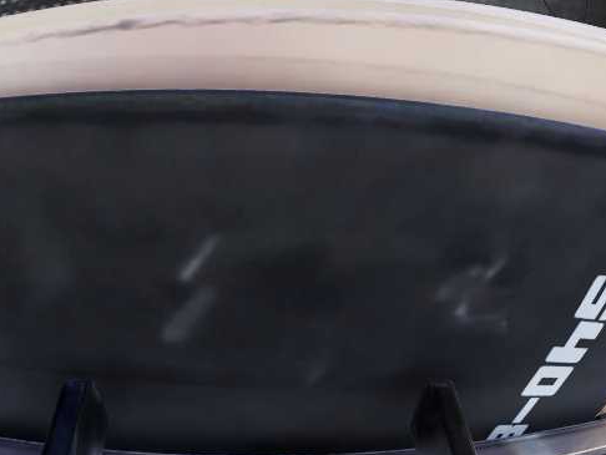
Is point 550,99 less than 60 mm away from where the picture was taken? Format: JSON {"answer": false}
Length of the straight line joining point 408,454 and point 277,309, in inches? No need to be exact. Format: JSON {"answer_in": 3}
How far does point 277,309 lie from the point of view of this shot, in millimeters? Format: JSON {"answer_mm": 107}
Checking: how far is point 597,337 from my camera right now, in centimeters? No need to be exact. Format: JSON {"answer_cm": 13}
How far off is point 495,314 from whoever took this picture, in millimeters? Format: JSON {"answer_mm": 114}
